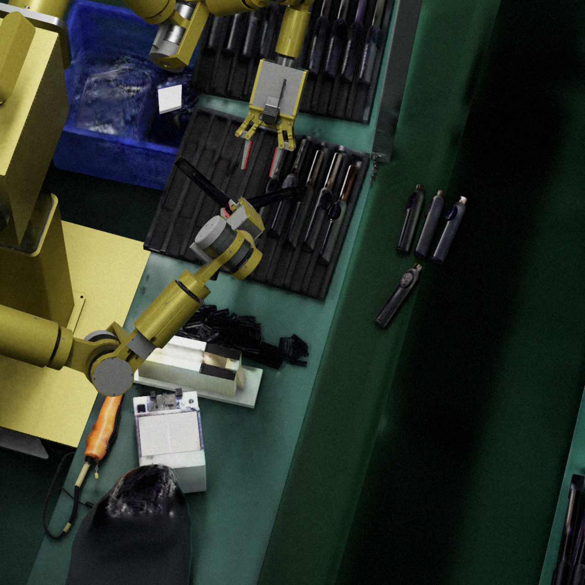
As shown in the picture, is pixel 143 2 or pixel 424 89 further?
pixel 424 89

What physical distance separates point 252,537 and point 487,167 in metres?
0.92

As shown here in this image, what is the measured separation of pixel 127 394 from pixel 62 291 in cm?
46.3

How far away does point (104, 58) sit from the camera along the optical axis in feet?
17.72

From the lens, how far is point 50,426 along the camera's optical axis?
474.2 centimetres

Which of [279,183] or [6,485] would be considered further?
[6,485]

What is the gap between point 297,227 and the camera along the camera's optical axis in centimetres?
439.6

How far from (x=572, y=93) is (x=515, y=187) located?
0.25 meters

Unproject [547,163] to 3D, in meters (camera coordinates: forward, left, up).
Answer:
(4.514, -0.518, 0.262)

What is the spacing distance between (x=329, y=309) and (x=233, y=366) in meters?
0.27

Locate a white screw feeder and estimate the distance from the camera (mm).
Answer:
[171,432], 4094 mm

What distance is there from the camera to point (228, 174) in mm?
4457

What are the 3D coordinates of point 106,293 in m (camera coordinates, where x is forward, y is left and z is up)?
(4.870, 0.408, -0.002)

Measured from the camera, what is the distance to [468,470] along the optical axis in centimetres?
424.3

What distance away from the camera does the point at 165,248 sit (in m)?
4.39

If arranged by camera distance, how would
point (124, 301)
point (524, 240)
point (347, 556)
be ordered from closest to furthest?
point (347, 556)
point (524, 240)
point (124, 301)

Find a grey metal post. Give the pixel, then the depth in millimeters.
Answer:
(383, 122), 4355 millimeters

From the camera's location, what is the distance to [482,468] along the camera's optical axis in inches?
167.15

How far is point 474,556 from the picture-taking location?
4.17 metres
